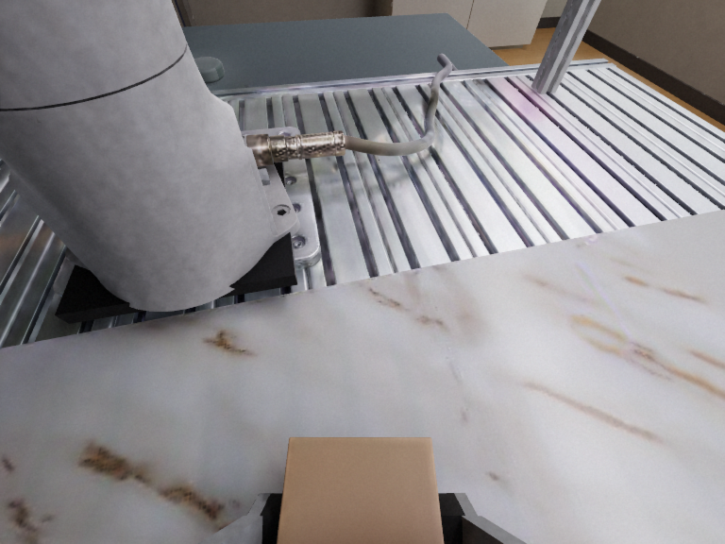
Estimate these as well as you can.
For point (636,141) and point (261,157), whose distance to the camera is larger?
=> Probably point (636,141).
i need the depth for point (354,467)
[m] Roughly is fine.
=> Roughly 0.12 m from the viewpoint.
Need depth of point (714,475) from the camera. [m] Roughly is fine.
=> 0.20 m from the camera.
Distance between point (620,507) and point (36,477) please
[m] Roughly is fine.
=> It comes to 0.36 m.
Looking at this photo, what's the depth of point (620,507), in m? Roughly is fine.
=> It's roughly 0.19 m from the lens.
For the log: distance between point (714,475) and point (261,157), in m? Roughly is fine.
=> About 0.41 m.
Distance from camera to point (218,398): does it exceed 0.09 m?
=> Yes.
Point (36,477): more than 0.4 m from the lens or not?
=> No.
